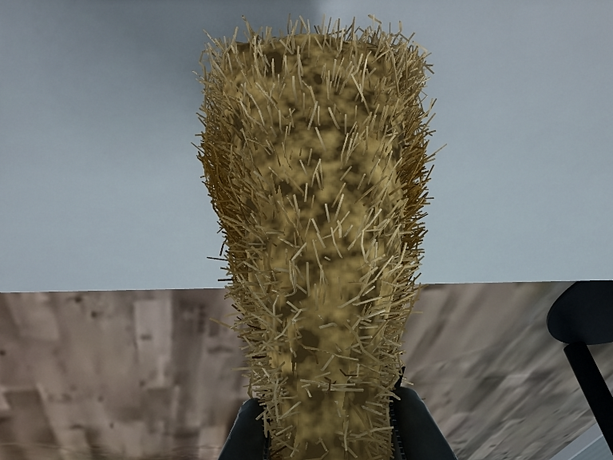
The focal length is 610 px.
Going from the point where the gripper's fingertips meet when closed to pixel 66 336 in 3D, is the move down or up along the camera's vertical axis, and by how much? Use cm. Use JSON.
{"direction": "down", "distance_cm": 25.9}

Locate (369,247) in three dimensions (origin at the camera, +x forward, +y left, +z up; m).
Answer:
(0.093, -0.010, -0.003)

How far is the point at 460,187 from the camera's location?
0.220 meters

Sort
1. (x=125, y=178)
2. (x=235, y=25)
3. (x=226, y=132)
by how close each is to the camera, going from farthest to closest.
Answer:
(x=125, y=178), (x=235, y=25), (x=226, y=132)

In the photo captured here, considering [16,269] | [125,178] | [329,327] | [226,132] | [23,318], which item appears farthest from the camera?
[23,318]

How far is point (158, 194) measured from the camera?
0.199 meters

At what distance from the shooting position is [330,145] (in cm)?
10.1

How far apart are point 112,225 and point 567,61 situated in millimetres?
155

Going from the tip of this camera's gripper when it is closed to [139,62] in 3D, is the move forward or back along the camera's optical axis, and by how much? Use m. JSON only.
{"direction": "forward", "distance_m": 0.059}

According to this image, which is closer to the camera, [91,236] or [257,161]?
[257,161]

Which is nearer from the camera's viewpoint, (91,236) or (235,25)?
(235,25)

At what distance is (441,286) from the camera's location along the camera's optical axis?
174.5 centimetres

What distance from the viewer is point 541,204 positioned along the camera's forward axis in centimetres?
23.5

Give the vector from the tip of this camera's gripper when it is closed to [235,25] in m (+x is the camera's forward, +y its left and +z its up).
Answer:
(0.055, 0.022, 0.084)

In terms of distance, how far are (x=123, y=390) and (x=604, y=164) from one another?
1.924 metres

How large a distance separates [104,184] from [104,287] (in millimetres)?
57

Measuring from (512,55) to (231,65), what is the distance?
0.326 feet

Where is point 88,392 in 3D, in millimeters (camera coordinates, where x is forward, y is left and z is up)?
(1907, 685, -512)

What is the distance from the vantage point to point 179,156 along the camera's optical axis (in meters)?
0.188

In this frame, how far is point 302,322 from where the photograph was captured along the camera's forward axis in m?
0.090

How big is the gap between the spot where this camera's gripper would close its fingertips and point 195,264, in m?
0.138

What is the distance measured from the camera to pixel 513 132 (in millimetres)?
202

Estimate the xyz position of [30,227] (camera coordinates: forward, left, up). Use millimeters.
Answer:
(201, 92, 1)

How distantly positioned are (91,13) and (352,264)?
0.331ft

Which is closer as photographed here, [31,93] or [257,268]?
[257,268]

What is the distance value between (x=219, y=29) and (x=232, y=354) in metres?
1.771

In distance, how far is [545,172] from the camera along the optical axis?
0.725 feet
